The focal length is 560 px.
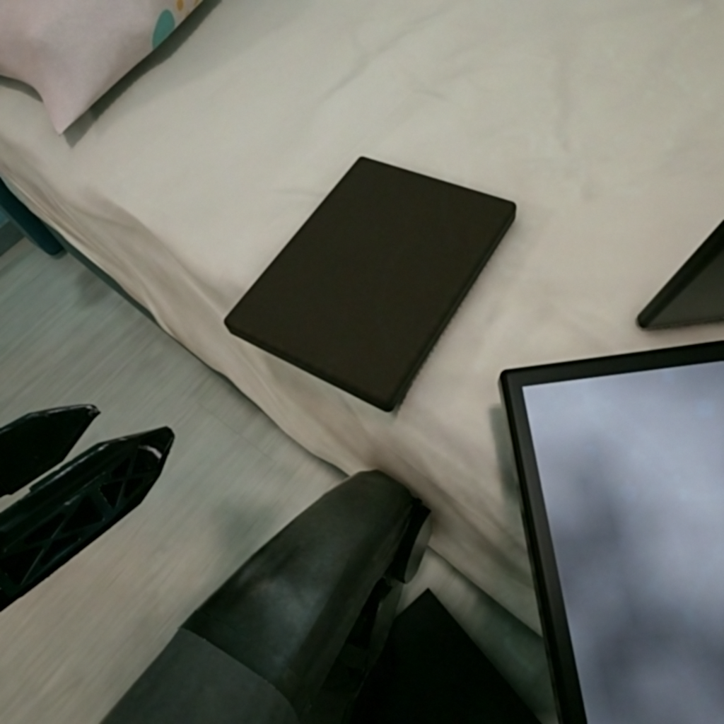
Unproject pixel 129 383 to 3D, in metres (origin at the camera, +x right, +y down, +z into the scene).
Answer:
(-0.413, 0.038, 0.991)

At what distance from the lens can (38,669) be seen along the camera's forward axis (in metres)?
0.768

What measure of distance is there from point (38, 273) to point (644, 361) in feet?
4.013

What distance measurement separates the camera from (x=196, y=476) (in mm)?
878

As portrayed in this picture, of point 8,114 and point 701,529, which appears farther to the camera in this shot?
point 8,114

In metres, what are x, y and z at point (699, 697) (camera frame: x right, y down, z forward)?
(0.147, 0.146, 0.243)

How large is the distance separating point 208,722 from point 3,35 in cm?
69.0

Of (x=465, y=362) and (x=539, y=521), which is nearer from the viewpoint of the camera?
(x=539, y=521)

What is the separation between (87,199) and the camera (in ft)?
1.913

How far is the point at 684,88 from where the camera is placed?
499 mm

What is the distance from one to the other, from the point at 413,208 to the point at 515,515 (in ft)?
0.805

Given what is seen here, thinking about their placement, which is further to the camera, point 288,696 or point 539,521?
point 288,696

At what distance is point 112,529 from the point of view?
85.5cm

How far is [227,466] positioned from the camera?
87.9 cm

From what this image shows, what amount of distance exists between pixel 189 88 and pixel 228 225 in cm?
23.2

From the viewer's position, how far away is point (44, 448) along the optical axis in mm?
271

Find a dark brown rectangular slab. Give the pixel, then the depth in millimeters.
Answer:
[368, 264], 427 millimeters

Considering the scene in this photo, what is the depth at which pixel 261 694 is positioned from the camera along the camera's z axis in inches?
11.96
